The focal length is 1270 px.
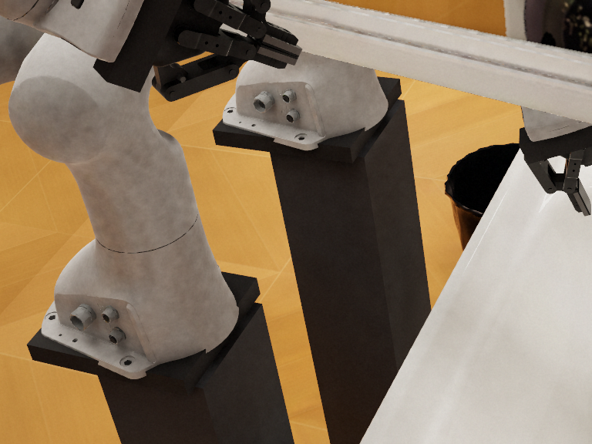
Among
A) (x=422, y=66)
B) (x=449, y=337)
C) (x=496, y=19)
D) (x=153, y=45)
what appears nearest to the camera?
(x=153, y=45)

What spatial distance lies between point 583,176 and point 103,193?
2.175 ft

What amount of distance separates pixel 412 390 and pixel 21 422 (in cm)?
139.8

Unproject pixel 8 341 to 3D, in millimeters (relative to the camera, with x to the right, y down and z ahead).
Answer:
(-617, 257, 2737)

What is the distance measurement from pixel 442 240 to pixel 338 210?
1097 millimetres

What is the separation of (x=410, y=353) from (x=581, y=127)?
1.082 ft

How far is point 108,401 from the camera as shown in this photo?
1.432m

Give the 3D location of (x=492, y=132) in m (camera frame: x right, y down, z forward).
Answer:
(0.476, -0.215, 3.078)

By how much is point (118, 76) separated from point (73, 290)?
59.5 cm

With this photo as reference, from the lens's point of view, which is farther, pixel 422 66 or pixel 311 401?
pixel 311 401

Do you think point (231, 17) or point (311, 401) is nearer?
point (231, 17)

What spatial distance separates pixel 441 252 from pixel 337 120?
115.8cm

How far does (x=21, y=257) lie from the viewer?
117.30 inches

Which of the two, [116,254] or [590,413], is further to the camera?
[590,413]

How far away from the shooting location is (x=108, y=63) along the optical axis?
0.806 m

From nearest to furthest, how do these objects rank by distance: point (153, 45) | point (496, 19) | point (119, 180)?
point (153, 45) → point (496, 19) → point (119, 180)

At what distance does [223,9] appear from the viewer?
0.889 meters

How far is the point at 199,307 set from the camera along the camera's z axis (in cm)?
133.6

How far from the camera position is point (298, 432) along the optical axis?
93.89 inches

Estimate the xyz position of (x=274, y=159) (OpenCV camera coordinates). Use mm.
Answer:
(-28, -84, 1706)

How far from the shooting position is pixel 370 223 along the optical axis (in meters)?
1.702

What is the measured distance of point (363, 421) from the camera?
1.963 meters

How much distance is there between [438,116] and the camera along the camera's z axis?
317.5 cm
